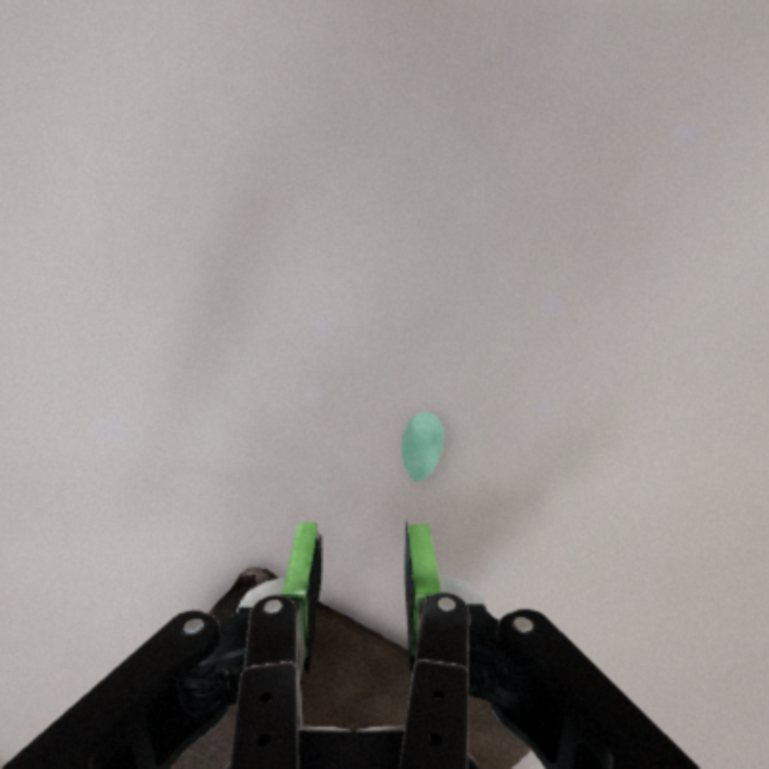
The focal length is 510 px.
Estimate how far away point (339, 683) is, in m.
0.23
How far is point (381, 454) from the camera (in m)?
0.21
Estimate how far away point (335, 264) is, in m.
0.18
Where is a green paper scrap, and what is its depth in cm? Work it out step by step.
Location: (420, 464)
Opposite edges: (422, 411), (422, 480)
Apparent size = 480 - 411 = 69 px
Real size ≈ 2.9 cm
Distance = focal length · real size / apparent size = 510 · 2.9 / 69 = 21.4 cm
